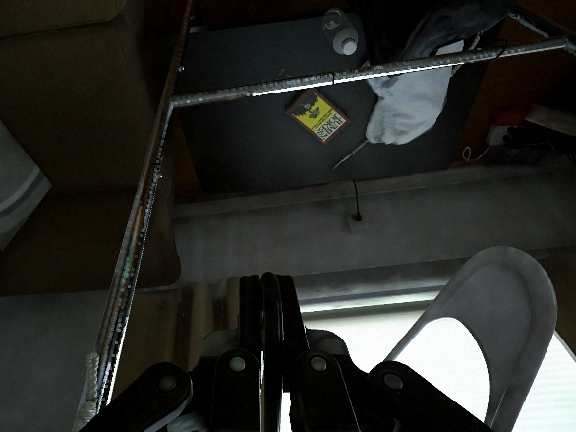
Question: distance from camera to the metal clothes rack at (112,342) in mm? Number only.
Answer: 339

Question: Next: the white coat hanger at (496,279) or the white rope, which is closer to the camera?
Answer: white coat hanger

Question: Grasp planning: width of the yellow soft cover book at (316,106) in mm? Number only.
Answer: 107

Question: Measure how far the clear plastic bottle at (334,28) and the yellow soft cover book at (316,106) are from each other. Measure in mm. Number only.
Answer: 274

